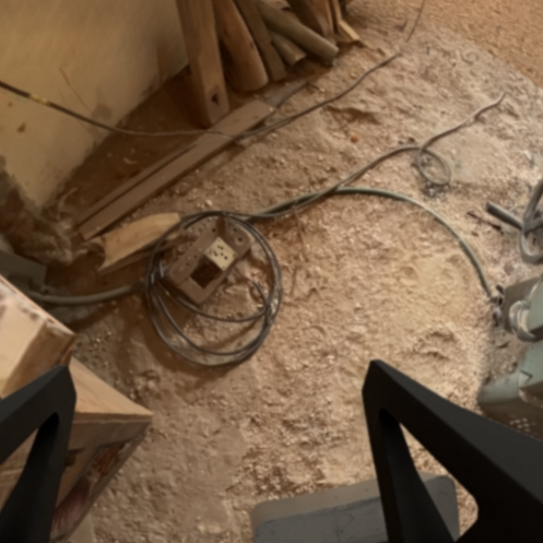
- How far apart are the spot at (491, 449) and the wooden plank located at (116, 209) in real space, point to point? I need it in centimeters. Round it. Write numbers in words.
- One hundred twenty-nine centimetres.
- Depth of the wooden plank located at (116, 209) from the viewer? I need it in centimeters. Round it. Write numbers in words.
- One hundred twenty centimetres.
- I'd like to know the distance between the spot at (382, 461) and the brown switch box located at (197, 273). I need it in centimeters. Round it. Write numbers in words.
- One hundred twelve centimetres.
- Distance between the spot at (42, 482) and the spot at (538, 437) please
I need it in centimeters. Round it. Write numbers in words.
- One hundred fifty-four centimetres.
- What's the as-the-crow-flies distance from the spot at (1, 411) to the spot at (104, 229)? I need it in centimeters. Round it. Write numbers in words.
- One hundred twenty-two centimetres.
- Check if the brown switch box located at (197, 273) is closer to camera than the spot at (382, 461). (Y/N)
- N.
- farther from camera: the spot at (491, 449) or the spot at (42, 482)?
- The spot at (42, 482).
